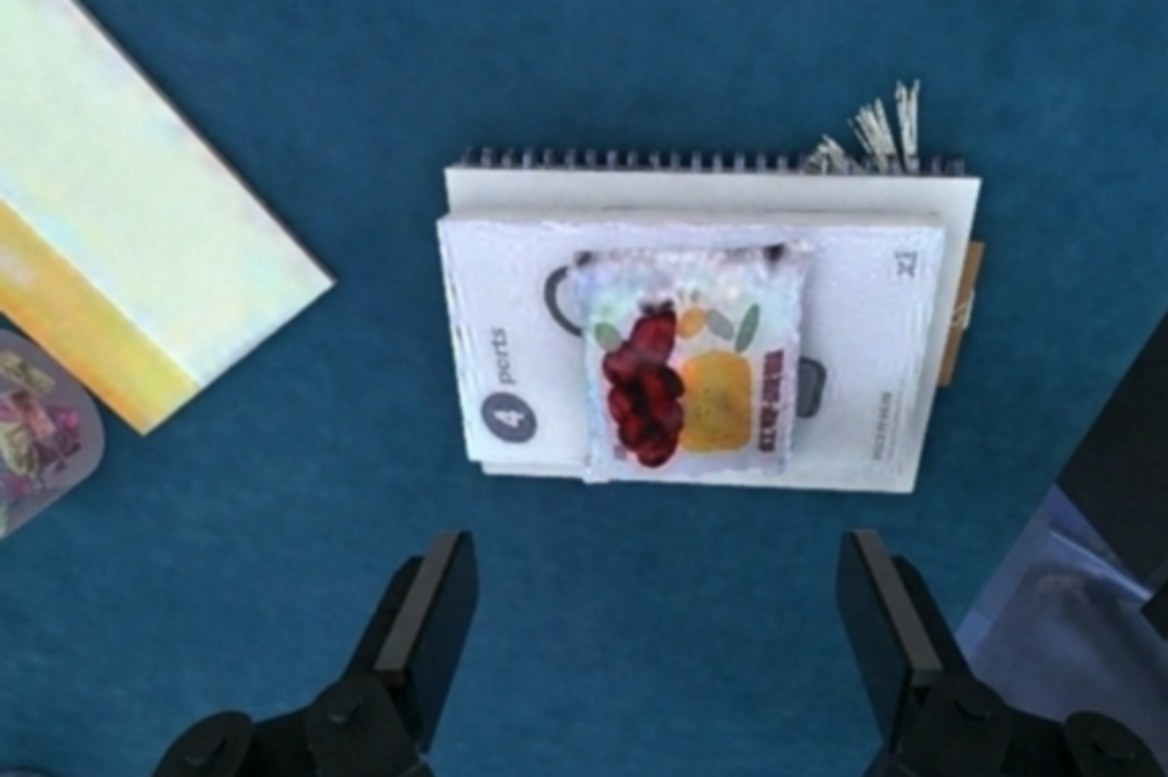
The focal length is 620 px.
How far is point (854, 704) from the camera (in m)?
0.38
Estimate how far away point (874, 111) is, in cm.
24.6
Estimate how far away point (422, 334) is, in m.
0.30
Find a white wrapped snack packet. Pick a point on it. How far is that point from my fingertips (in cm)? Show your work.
Where the fingertips would meet: at (657, 542), depth ≈ 15.1 cm
White wrapped snack packet: at (682, 332), depth ≈ 22.5 cm
Forward = object depth − fingertip depth = 22.5 − 15.1 = 7.4 cm
Right of the fingertips ≈ 0.9 cm
Down from the fingertips ≈ -4.9 cm
Straight-line distance = √(forward² + right² + down²) = √(7.4² + 0.9² + (-4.9)²) = 8.9 cm
